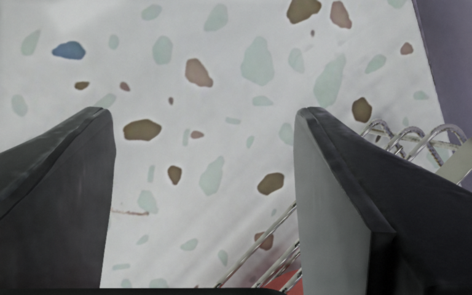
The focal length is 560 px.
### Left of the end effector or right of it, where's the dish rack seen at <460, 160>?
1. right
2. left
1

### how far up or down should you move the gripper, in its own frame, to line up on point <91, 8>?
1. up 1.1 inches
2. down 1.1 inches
1

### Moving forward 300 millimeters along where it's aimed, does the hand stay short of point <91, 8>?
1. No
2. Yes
1

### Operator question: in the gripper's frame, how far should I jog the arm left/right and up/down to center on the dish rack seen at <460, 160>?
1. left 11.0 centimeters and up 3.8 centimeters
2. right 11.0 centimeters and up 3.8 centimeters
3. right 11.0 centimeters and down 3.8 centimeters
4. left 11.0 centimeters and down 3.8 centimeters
3

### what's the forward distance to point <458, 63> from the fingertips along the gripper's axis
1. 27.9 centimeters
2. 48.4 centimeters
1

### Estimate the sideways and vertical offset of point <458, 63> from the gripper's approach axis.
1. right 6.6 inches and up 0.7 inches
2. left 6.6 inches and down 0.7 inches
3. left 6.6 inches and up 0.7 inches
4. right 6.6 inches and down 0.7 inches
4

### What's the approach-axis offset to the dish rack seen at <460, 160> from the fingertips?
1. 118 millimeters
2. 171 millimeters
1

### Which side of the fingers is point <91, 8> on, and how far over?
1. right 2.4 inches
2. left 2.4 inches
2

